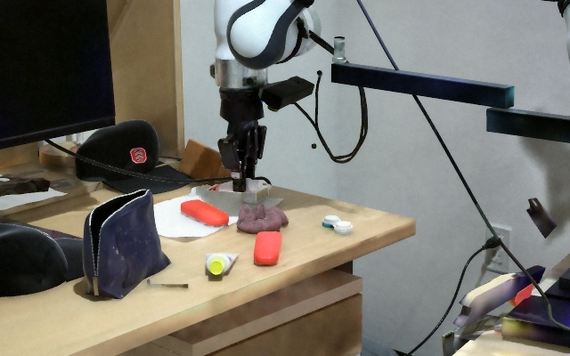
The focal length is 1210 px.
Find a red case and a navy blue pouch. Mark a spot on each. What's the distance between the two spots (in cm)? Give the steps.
Red case: at (264, 246), depth ≈ 186.5 cm
Navy blue pouch: at (126, 245), depth ≈ 172.4 cm
Offset across the image ≈ 19.4 cm
Depth offset = 186.5 - 172.4 = 14.1 cm
Distance = √(offset across the image² + depth offset²) = √(19.4² + 14.1²) = 24.0 cm
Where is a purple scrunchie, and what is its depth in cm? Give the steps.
Pixel: (270, 219)
Opposite edges: (238, 219), (288, 219)
Apparent span = 288 - 238 = 50 px
Actual span ≈ 8.4 cm
Distance from the camera = focal length · actual span / apparent span = 1210 · 8.4 / 50 = 203.3 cm
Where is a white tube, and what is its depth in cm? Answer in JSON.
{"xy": [208, 257], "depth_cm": 179.8}
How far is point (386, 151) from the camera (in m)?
3.05
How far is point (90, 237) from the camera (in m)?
1.69
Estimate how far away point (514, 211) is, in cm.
283.3
